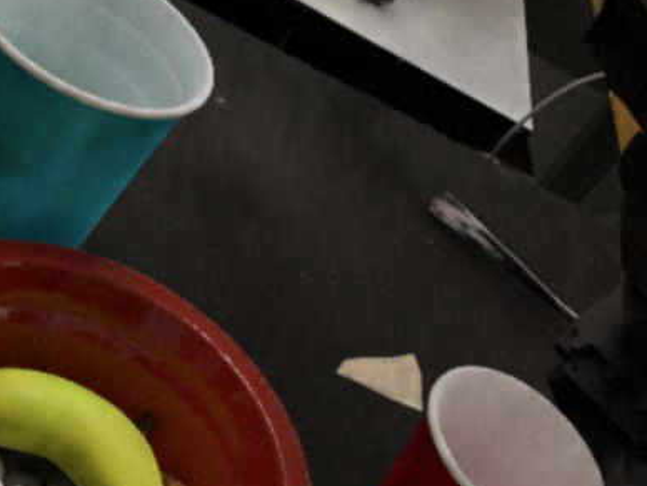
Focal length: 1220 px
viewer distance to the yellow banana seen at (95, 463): 41.4 cm.
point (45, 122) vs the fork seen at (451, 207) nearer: Point (45, 122).
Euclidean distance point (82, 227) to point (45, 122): 6.3 cm.
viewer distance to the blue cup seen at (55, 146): 43.6 cm.
